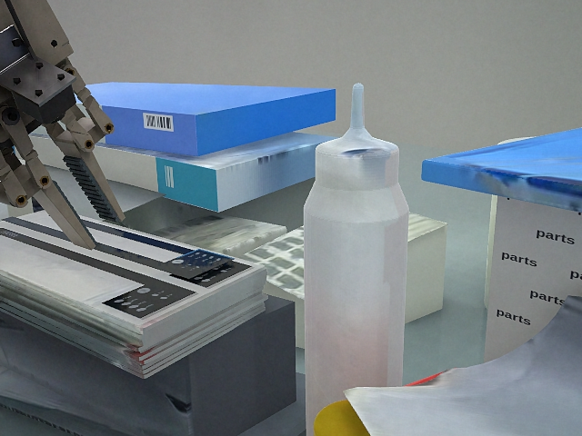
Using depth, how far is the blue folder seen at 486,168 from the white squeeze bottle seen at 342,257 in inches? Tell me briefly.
Around 3.9 inches, point to point.
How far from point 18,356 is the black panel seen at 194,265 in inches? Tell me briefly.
They're about 7.6 inches apart.
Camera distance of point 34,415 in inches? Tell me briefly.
The depth is 17.7 inches.
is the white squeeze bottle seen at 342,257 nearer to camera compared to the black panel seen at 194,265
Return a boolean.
true
